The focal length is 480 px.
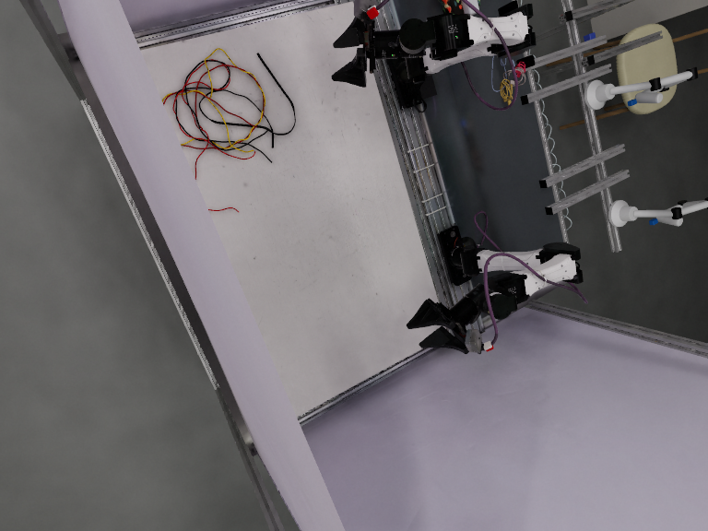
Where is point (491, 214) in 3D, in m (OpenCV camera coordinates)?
(0.485, -0.180, 1.689)

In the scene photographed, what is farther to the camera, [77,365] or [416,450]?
[77,365]

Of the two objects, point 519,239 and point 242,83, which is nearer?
point 242,83

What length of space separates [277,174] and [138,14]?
500 millimetres

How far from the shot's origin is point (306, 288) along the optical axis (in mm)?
1442

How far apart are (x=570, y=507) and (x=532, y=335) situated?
0.725 metres

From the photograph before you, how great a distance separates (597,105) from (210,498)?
235.2cm

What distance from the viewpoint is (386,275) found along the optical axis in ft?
5.078

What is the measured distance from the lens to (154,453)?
2.081m

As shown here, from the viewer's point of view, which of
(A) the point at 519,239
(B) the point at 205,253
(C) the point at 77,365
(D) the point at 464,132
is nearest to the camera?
(B) the point at 205,253

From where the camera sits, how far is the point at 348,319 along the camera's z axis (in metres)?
1.512

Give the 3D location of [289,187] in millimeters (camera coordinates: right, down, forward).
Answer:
(-185, -224, 1384)

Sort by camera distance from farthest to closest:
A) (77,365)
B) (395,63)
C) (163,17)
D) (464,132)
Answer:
(77,365) > (464,132) > (395,63) > (163,17)

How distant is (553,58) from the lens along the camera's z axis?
1.676 m

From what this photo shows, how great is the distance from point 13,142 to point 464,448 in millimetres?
1848

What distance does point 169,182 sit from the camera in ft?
1.744

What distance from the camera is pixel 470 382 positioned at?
1.495m

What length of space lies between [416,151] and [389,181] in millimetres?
136

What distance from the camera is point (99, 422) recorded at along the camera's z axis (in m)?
1.976

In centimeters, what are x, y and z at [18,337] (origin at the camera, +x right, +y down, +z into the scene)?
(-127.4, 27.5, 182.6)

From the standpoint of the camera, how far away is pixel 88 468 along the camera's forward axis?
77.97 inches

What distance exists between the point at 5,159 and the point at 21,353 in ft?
2.380

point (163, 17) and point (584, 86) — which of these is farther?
point (584, 86)
